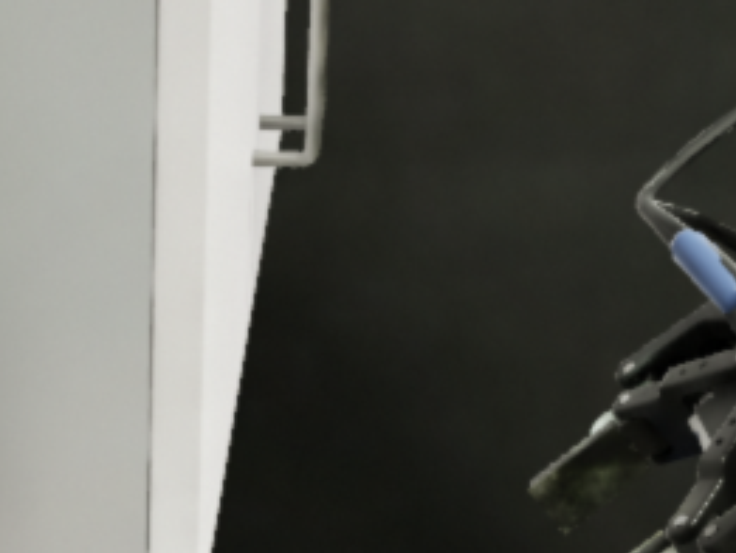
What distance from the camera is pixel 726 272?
85.7 centimetres

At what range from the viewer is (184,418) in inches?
39.31

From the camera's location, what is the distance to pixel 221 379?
1.126 metres

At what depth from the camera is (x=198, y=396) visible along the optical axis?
3.267 feet

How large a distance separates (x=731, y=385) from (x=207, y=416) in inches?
8.84

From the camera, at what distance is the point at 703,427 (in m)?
0.890

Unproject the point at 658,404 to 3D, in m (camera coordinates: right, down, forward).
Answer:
(0.098, 0.043, 0.922)

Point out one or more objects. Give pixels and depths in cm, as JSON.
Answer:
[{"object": "door", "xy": [195, 114], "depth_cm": 96.5}]

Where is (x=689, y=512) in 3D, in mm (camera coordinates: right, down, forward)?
(100, 73, 845)

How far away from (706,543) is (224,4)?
1.041 feet

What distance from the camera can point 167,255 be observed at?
0.980m

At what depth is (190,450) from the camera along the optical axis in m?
1.002

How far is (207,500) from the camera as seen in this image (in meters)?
1.055

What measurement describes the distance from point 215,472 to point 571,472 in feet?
0.722

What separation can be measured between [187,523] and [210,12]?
194 millimetres
